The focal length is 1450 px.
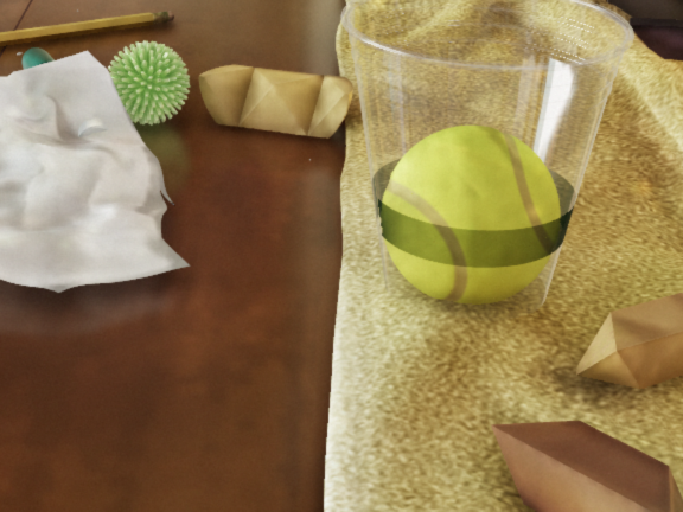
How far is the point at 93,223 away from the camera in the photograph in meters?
0.568

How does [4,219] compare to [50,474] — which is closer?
[50,474]

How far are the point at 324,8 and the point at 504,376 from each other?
0.467 m

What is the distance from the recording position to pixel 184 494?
427 millimetres

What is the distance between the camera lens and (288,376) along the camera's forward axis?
1.611ft

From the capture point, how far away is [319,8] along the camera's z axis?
89.7cm

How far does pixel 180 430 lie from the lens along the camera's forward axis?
458 mm

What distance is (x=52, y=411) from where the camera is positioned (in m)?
0.466

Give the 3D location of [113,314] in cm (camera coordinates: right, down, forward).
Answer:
(-8.2, 2.1, 52.7)

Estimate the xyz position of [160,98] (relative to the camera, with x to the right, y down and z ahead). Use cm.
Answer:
(-8.5, -7.4, 69.0)

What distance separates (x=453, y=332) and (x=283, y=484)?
3.66 inches

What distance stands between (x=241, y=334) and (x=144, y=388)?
4.9 centimetres

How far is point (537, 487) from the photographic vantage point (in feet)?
1.345

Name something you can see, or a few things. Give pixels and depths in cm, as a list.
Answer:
- green spiky ball (153,66): 68.8 cm
- white crumpled paper towel (71,210): 58.3 cm
- yellow pencil (122,20): 83.8 cm
- tan faceted block (230,84): 70.4 cm

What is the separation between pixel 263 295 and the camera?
0.544 m

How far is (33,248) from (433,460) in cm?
18.8

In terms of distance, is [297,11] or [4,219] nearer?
[4,219]

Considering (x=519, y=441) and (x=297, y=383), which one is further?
(x=297, y=383)
